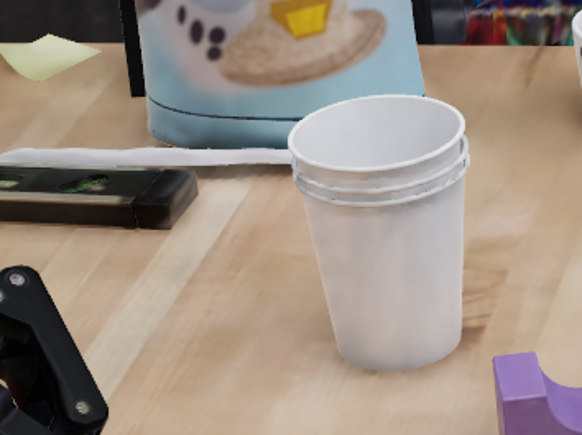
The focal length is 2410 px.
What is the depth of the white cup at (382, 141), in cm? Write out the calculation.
Physical span ≈ 7.9 cm
Edges: (288, 141), (459, 141)
Span in the image = 459 - 288 = 171 px
Distance from the camera = focal length * physical span / span in the image = 2410 * 7.9 / 171 = 111.3 cm
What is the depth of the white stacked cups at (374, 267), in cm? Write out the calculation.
Physical span ≈ 6.4 cm
Edges: (320, 274), (463, 258)
Span in the image = sqrt((463 - 320)^2 + (274 - 258)^2) = 144 px
Distance from the camera = focal length * physical span / span in the image = 2410 * 6.4 / 144 = 107.1 cm
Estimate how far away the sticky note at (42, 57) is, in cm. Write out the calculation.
Physical span ≈ 5.7 cm
Edges: (8, 63), (98, 49)
Span in the image = sqrt((98 - 8)^2 + (63 - 49)^2) = 91 px
Distance from the camera = focal length * physical span / span in the image = 2410 * 5.7 / 91 = 151.0 cm
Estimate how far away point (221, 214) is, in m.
1.250
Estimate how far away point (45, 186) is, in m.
1.267
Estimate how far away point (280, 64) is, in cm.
126.9
